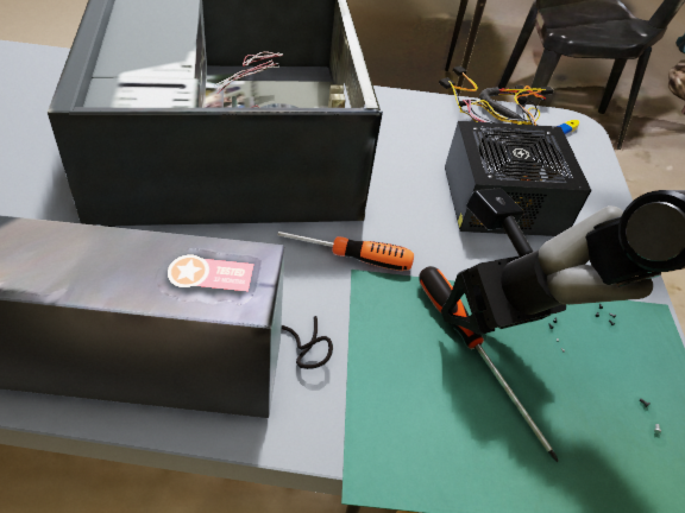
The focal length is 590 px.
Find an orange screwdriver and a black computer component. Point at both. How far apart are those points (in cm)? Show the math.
Orange screwdriver: pixel (382, 258), depth ~ 73.9 cm
Black computer component: pixel (519, 145), depth ~ 81.4 cm
Offset in the image plane ~ 25.1 cm
Depth offset = 81.4 - 73.9 = 7.5 cm
Distance = sqrt(offset in the image plane**2 + depth offset**2) = sqrt(25.1**2 + 7.5**2) = 26.2 cm
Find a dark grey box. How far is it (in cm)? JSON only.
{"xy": [5, 322], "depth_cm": 51.8}
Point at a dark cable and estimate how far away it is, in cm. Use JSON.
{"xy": [308, 346], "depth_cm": 64.8}
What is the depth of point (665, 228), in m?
0.451
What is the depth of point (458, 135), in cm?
83.8
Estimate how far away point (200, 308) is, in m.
0.502
